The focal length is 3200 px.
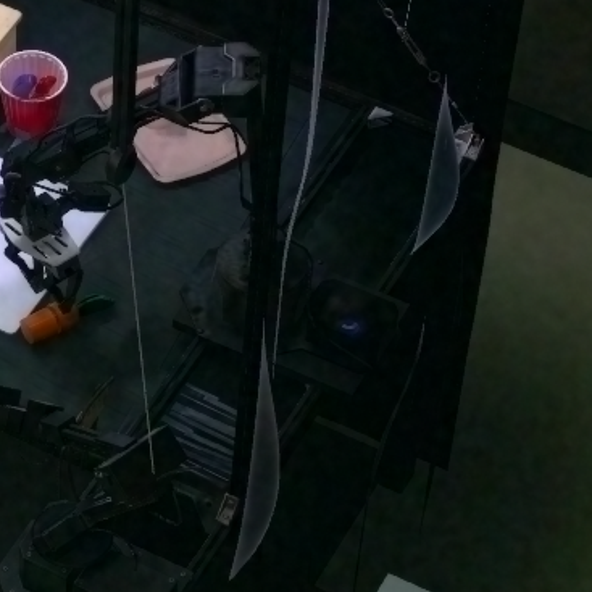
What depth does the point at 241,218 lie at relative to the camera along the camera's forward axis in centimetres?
449.4

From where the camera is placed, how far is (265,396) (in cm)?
381.6

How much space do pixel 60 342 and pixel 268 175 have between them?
0.745m

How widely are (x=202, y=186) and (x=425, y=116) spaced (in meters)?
0.352

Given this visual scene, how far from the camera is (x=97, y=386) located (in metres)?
4.276

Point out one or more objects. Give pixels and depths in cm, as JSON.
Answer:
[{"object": "orange toy carrot", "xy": [65, 320], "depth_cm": 430.6}]

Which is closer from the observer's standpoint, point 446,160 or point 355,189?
point 446,160

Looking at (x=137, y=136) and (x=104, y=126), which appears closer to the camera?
(x=104, y=126)

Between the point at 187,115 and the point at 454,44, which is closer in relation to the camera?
the point at 187,115

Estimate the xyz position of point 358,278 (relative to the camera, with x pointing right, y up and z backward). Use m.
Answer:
(0.087, 0.025, -4.438)

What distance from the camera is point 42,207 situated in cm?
420.9

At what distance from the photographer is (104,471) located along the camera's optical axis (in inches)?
146.80

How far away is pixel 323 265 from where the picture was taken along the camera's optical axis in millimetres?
4396

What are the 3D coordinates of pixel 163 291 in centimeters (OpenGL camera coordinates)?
(-18.2, 0.7, -439.5)

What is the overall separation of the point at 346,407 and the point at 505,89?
859 mm

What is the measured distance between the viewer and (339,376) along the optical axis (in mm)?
4275

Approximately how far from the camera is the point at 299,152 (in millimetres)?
4588

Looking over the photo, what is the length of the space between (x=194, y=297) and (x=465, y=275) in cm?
64.1
